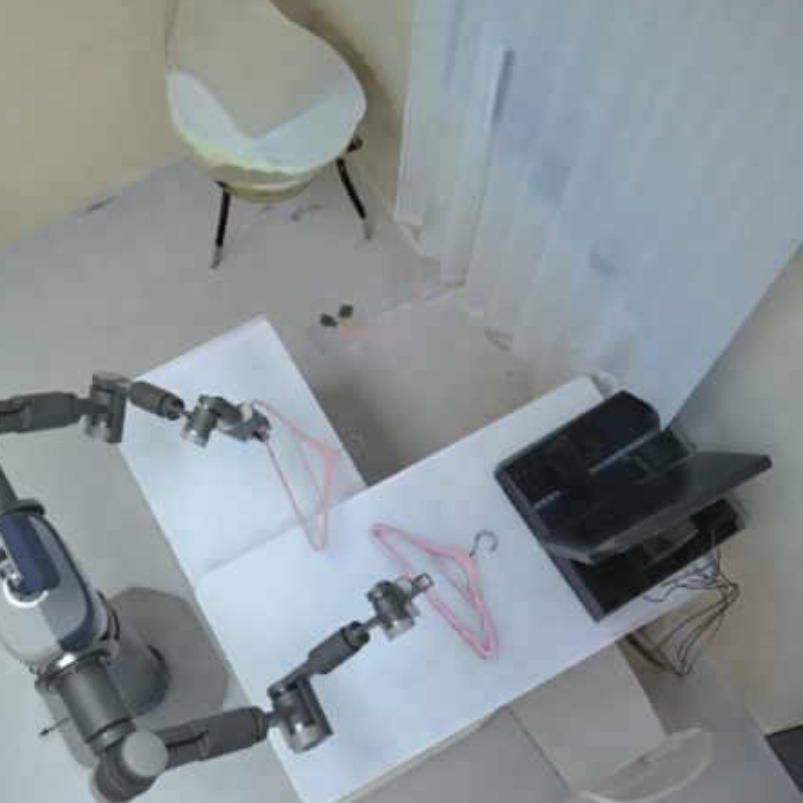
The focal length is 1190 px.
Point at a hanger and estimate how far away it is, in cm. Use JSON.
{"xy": [454, 553], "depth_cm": 280.3}
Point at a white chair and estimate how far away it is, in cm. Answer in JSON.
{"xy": [600, 729], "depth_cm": 301.7}
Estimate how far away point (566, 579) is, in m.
2.786
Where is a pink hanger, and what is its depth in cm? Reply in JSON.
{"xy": [325, 450], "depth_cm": 282.5}
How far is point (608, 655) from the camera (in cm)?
306.9
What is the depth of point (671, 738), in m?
2.945
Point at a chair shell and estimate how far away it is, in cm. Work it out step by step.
Position in the image: (223, 111)
Endpoints: (167, 88), (360, 88)
Size in the image = 360 − 167 = 193 px
Real size ≈ 53.8 cm
Distance from the camera = focal length × real size ÷ size in the image = 1190 × 53.8 ÷ 193 = 331.7 cm
